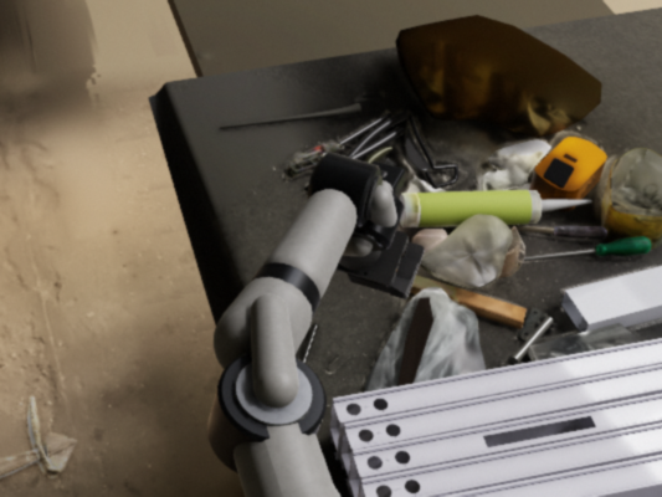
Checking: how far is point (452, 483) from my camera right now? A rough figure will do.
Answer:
4ft
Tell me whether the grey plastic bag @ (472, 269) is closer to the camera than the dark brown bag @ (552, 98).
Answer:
yes
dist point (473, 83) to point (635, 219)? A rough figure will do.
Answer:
1ft
